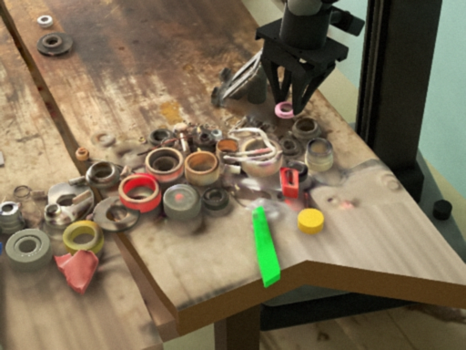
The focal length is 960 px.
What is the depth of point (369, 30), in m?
1.894
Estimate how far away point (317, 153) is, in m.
1.230
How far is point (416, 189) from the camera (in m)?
2.094
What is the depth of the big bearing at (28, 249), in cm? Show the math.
Actual size ~ 5.2 cm
Edge pixels: (7, 257), (50, 243)
Size in the image = sqrt((50 - 7)**2 + (257 - 243)**2) = 45 px
Distance from the camera = focal length * actual size / size in the image = 960 * 5.2 / 45 = 110.9 cm
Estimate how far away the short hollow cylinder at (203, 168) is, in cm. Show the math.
Actual size ~ 4.4 cm
Edge pixels: (184, 168), (219, 168)
Size in the image = 219 - 184 = 35 px
Distance from the camera = focal length * actual size / size in the image = 960 * 4.4 / 35 = 120.7 cm
